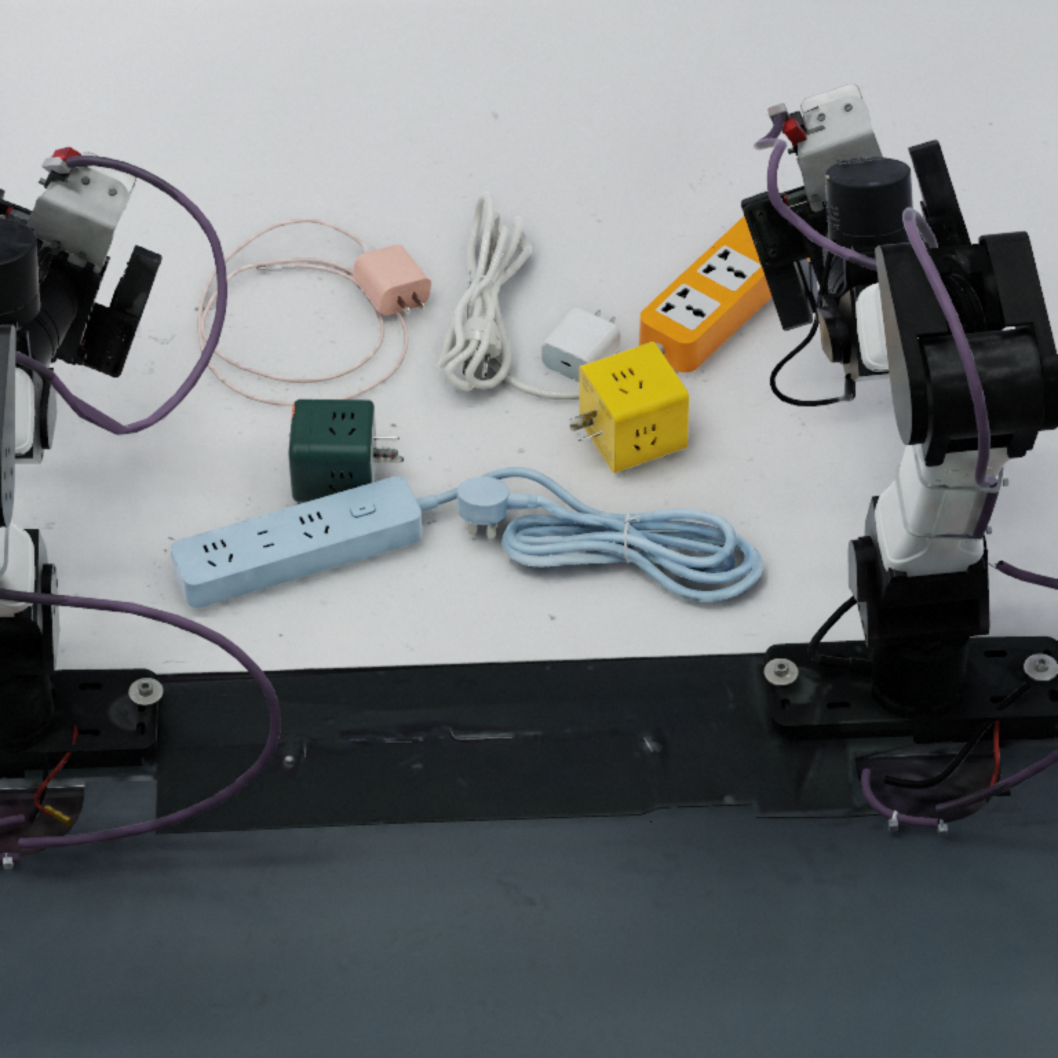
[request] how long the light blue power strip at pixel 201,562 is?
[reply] 19 centimeters
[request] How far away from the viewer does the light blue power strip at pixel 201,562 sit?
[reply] 277 centimeters
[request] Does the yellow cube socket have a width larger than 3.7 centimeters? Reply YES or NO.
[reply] YES
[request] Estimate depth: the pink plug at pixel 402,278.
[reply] 295 centimeters
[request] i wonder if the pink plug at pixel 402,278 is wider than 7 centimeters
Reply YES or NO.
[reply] NO
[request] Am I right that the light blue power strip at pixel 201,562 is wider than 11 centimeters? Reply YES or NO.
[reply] NO
